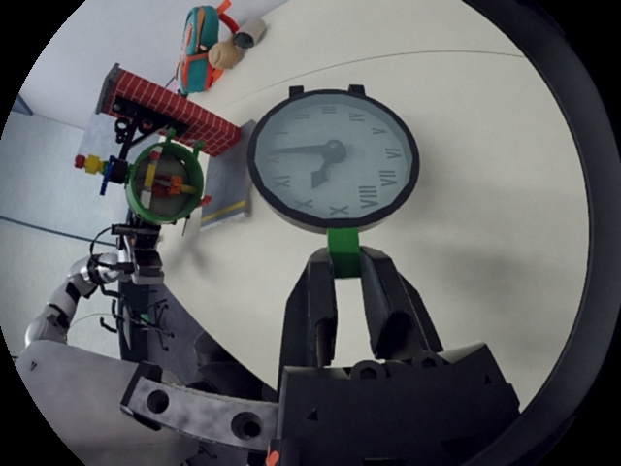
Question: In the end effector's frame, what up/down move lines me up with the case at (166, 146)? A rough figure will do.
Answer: 5 centimeters up

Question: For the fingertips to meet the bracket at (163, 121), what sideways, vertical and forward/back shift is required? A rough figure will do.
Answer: 21 centimeters to the left; 8 centimeters up; 17 centimeters forward

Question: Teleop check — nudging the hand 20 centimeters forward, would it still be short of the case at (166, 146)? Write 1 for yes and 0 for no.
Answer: 0

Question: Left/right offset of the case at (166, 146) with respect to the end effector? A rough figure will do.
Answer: 19 centimeters to the left

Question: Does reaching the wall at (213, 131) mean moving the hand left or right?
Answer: Left

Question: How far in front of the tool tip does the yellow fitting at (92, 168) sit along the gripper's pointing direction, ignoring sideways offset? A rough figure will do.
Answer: 7 centimeters

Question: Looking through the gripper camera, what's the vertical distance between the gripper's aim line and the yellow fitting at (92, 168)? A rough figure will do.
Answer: 5 centimeters up

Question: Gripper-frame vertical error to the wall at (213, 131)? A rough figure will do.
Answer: 5 centimeters up

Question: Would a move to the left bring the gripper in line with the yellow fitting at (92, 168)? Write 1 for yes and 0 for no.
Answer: 1

